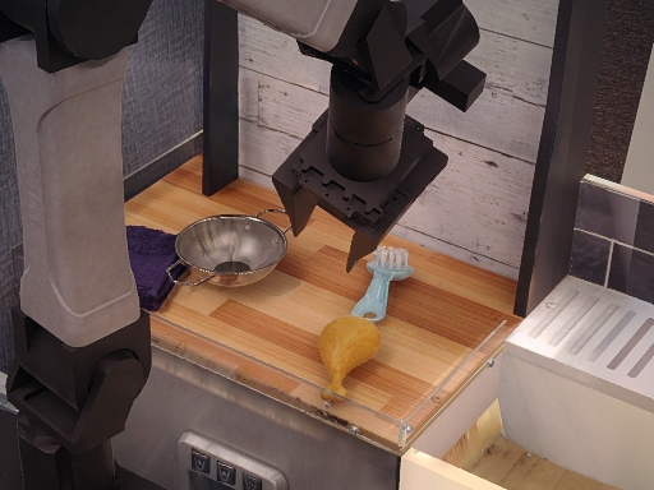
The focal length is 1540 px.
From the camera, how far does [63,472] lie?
101.7cm

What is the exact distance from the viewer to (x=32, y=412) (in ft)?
3.325

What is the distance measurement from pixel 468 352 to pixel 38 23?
1.737 feet

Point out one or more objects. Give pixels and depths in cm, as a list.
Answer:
- drumstick (351, 338): 120.9 cm
- scrub brush (373, 301): 129.4 cm
- silver metal colander (222, 237): 135.7 cm

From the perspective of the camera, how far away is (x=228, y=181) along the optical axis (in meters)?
1.455

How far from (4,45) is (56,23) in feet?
0.226

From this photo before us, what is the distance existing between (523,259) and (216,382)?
271mm

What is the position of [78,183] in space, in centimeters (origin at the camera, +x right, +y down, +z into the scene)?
(-14.8, -3.7, 91.5)

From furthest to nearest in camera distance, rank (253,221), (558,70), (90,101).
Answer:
1. (253,221)
2. (558,70)
3. (90,101)

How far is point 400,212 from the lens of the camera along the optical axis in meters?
1.183

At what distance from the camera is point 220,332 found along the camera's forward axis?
1.262 meters

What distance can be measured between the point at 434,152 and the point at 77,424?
0.385 meters

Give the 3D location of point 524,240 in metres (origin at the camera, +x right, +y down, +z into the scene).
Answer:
(0.161, -0.004, 1.255)

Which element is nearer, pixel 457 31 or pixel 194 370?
pixel 457 31

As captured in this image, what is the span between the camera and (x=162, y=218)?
1405 mm

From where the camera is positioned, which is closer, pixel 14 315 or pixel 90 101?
pixel 90 101

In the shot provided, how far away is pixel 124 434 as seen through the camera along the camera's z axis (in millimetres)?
1372

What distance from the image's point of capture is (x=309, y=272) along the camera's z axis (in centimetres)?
133.7
